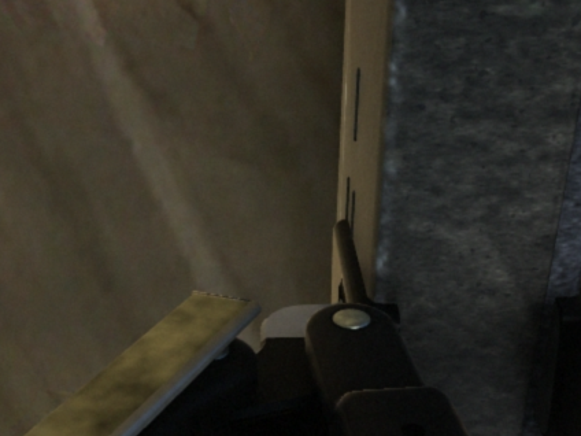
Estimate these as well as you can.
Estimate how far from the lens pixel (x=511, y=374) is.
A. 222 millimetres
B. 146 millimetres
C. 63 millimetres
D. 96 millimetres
B. 146 millimetres

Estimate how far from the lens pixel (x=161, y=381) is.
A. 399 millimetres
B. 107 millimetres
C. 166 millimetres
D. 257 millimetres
B. 107 millimetres

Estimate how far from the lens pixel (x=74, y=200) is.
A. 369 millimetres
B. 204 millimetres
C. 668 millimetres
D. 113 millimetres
B. 204 millimetres

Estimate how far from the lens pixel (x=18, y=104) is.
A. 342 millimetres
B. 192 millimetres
B. 192 millimetres

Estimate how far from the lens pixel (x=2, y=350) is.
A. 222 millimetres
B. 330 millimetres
A. 222 millimetres

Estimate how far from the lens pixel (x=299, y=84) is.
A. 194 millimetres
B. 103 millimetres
A. 194 millimetres

